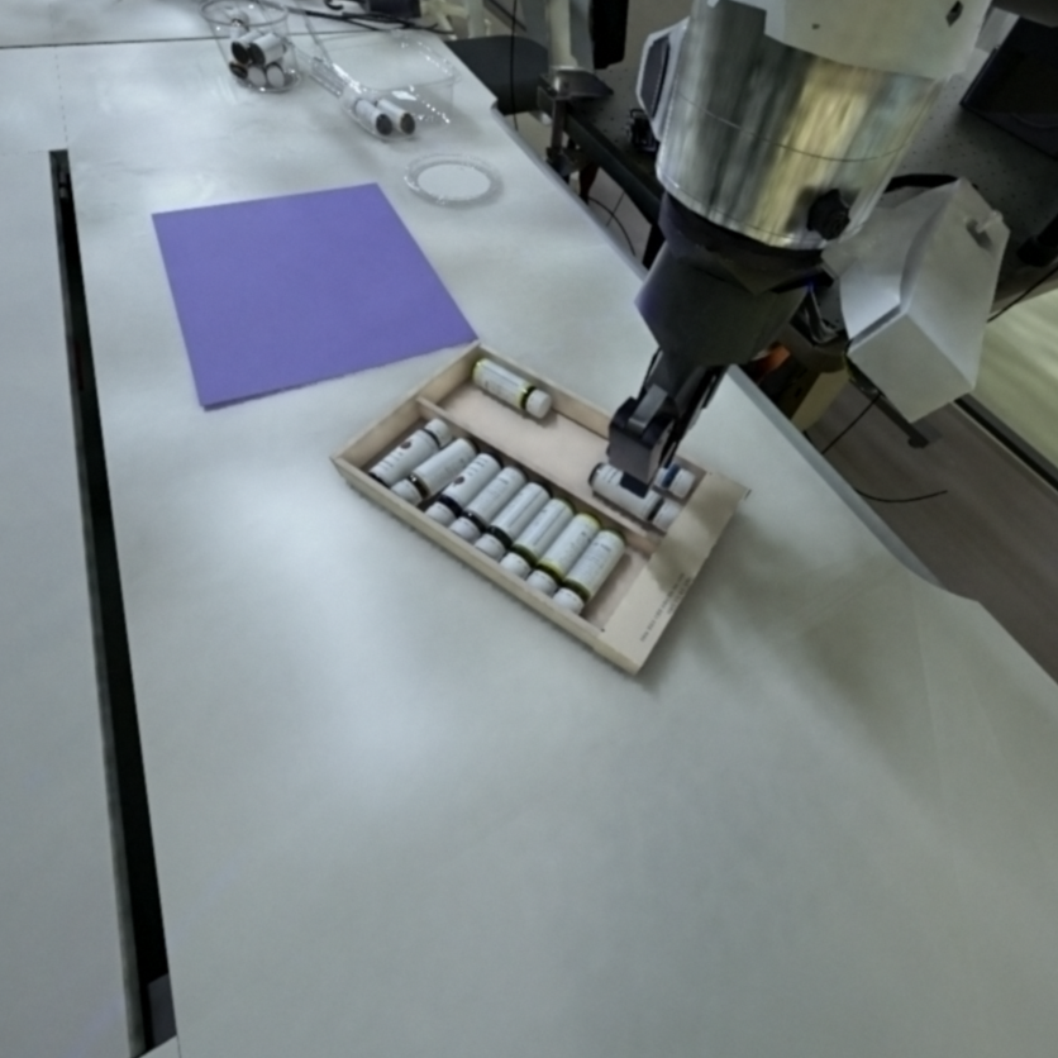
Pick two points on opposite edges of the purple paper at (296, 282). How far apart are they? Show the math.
Real size: about 25.9 cm
Edges: (175, 311), (423, 253)
Apparent size = sqrt((423 - 175)^2 + (311 - 253)^2) = 255 px
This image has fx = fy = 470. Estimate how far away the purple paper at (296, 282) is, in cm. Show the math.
Distance = focal length * real size / apparent size = 470 * 25.9 / 255 = 47.7 cm
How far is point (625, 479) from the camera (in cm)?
33.2
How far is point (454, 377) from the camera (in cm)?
43.9
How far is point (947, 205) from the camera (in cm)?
19.2
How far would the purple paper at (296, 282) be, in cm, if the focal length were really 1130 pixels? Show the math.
Distance = focal length * real size / apparent size = 1130 * 25.9 / 255 = 114.8 cm
